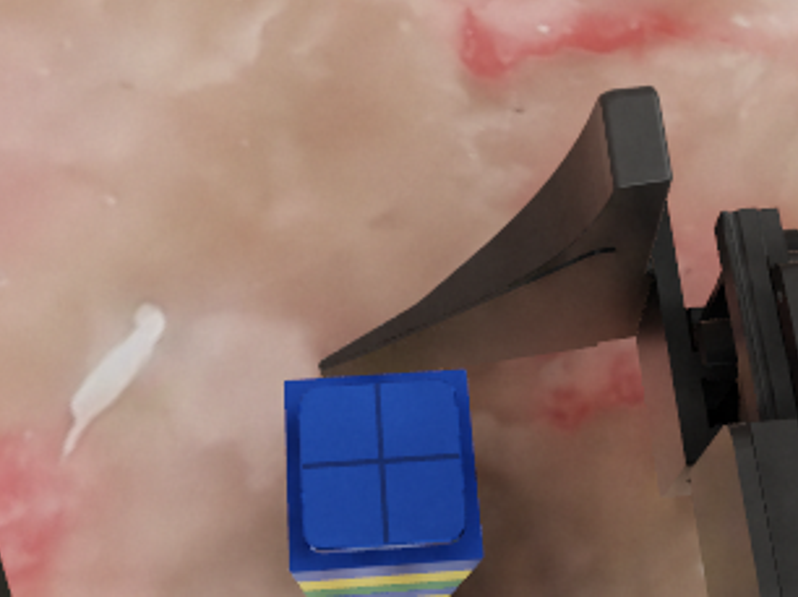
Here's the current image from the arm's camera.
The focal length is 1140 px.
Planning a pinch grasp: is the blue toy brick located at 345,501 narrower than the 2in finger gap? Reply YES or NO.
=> YES.
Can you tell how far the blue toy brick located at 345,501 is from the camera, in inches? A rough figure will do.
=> 7in.
